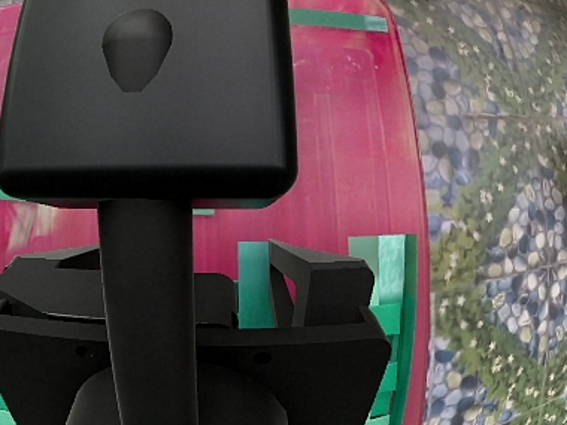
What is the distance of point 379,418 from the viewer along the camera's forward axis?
18.6 cm

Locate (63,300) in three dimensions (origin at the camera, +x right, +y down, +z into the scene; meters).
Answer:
(-0.056, 0.024, 0.087)

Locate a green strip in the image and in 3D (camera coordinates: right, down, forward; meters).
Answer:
(375, 21), at (0.079, -0.152, 0.281)

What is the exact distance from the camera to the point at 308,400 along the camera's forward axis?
89 millimetres

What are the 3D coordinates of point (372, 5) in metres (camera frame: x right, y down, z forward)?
(0.079, -0.169, 0.284)

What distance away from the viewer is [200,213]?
0.802 ft

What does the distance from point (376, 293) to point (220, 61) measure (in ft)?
0.54

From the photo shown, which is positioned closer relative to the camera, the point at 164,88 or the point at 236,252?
the point at 164,88

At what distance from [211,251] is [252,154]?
0.682 feet

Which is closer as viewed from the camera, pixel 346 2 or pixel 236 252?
pixel 236 252

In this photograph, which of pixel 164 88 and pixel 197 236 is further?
pixel 197 236

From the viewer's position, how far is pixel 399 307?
0.19 meters

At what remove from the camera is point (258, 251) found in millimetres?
177

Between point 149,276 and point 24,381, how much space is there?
0.215ft

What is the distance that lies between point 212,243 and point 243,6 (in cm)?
21.0

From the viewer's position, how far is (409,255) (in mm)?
190

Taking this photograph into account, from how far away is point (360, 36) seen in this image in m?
0.28

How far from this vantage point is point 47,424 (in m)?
0.08
